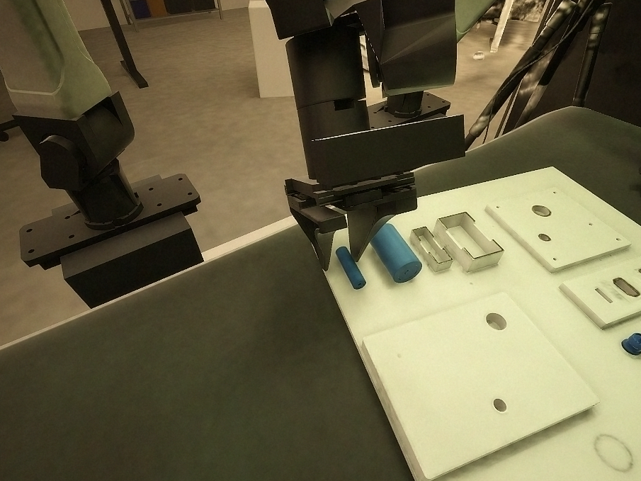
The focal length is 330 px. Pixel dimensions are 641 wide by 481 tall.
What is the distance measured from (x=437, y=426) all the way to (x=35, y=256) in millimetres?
432

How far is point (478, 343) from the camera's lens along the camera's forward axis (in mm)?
281

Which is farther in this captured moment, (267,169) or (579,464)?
(267,169)

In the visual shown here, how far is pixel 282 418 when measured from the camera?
26.1 centimetres

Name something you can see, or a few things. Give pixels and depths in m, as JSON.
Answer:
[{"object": "thin blue cylinder", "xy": [343, 258], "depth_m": 0.348}, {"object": "large blue cylinder", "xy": [387, 237], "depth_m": 0.343}]

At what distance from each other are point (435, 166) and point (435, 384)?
33.4cm

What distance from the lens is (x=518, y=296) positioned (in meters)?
0.330

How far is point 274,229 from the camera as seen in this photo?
1155mm

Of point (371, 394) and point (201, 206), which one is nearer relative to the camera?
point (371, 394)

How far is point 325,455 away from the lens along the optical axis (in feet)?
0.798

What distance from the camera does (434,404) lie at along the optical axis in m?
0.248

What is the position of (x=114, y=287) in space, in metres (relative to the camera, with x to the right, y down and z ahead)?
(-0.249, 0.057, 0.402)

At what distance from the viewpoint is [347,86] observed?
24.0 centimetres

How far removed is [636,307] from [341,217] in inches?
11.82

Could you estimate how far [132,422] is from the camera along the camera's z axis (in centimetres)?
26.0

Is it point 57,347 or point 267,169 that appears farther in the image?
point 267,169

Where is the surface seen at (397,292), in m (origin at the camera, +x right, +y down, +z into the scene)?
(0.078, 0.052, 0.333)

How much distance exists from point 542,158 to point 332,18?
1.503 ft
